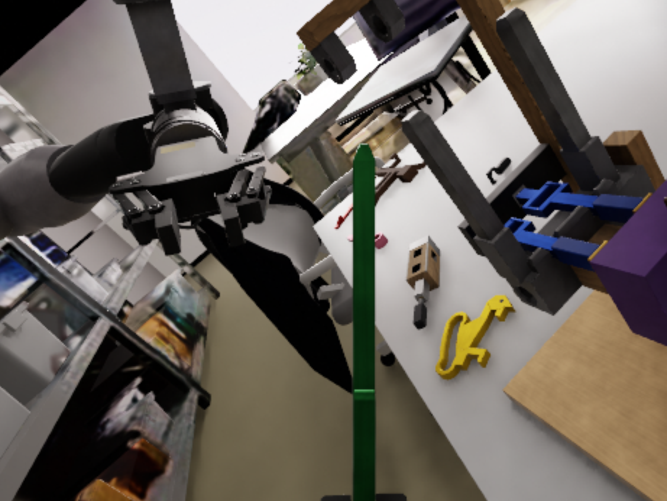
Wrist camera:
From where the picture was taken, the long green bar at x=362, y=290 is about 10.2 cm away.
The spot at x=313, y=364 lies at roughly 114.7 cm from the camera.
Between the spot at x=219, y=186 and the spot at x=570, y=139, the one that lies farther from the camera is the spot at x=219, y=186.
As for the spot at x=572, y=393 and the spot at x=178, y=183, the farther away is the spot at x=572, y=393.
